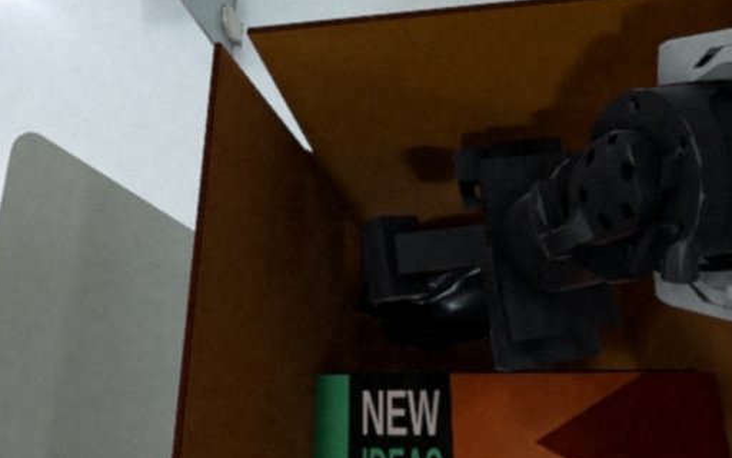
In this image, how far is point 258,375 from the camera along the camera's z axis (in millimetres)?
302

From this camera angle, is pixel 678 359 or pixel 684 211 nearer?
pixel 684 211

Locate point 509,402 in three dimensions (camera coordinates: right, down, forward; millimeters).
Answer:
(98, 119, 375)

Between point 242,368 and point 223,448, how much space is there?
0.040m

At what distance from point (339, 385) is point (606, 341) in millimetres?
293

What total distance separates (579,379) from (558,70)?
0.672ft

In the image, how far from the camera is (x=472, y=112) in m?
0.355

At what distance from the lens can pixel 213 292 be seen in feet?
0.855

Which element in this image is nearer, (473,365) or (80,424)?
(80,424)

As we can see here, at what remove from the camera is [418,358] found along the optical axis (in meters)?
0.566

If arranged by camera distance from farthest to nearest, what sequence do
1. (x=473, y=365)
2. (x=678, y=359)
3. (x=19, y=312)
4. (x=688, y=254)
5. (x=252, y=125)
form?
(x=473, y=365) > (x=678, y=359) > (x=19, y=312) > (x=252, y=125) > (x=688, y=254)

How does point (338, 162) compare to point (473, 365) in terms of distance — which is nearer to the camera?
point (338, 162)

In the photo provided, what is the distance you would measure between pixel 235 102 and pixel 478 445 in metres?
0.269

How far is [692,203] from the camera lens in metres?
0.161

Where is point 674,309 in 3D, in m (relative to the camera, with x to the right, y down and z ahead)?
(0.242, 0.063, 0.427)

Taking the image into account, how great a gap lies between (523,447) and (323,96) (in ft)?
0.864

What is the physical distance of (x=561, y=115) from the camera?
0.356 m

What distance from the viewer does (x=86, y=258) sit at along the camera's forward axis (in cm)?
40.4

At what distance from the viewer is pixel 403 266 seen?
0.909 ft

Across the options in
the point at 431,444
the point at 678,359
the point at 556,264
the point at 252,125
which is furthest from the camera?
the point at 678,359

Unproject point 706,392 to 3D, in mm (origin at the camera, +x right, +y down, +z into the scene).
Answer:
(223, 107, 356)

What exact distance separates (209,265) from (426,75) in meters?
0.163

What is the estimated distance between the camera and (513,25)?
0.907 ft
